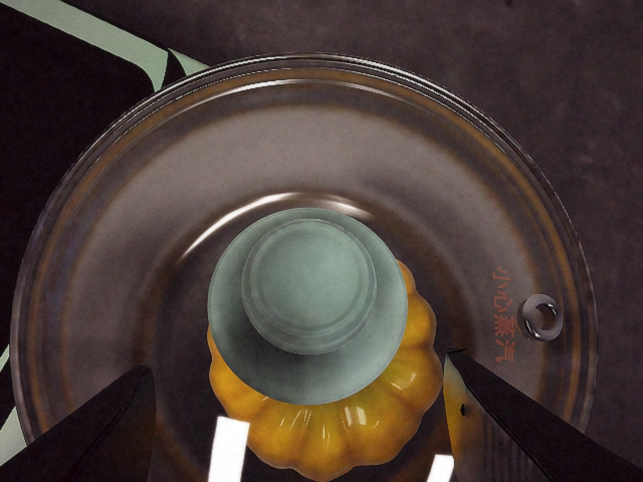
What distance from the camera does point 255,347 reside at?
0.550 ft

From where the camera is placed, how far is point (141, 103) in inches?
7.98

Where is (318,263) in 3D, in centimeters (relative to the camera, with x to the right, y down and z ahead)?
(-0.1, 0.5, 15.0)

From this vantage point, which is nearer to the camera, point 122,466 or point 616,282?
point 122,466

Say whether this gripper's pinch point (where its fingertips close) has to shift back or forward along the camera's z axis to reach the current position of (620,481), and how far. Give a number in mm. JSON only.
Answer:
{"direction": "back", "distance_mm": 44}

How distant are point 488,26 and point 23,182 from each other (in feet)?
0.82

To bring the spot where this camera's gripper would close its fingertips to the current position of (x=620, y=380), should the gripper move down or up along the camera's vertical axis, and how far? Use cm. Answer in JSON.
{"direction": "down", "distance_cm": 4.0}

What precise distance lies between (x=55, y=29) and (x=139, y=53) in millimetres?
40

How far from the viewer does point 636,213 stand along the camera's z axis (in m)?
0.36

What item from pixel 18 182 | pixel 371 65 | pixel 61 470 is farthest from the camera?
pixel 18 182

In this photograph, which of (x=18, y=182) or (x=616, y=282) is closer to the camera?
(x=18, y=182)

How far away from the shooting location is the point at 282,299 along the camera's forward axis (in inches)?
5.80

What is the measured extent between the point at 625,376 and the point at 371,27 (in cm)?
21.9

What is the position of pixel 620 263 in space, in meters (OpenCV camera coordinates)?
(0.148, 0.011, 0.349)

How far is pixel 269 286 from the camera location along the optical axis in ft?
0.49

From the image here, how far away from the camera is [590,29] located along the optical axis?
0.39 metres

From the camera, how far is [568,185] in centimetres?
35.9

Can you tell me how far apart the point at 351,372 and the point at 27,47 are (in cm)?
23.8

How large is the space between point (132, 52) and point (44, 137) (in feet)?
0.17

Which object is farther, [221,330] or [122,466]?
[221,330]

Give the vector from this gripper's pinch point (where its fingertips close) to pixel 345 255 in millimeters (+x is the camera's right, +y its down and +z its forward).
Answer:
(9, -23, 24)

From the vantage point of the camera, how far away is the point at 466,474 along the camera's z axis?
11.0 cm

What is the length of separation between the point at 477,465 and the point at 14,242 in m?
0.24

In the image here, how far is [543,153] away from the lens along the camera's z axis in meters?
0.36

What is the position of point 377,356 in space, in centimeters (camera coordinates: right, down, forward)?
(1.3, 2.8, 17.0)

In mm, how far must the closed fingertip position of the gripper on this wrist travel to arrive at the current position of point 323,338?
21

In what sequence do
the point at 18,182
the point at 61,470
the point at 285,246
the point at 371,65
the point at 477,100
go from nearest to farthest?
the point at 61,470, the point at 285,246, the point at 371,65, the point at 18,182, the point at 477,100
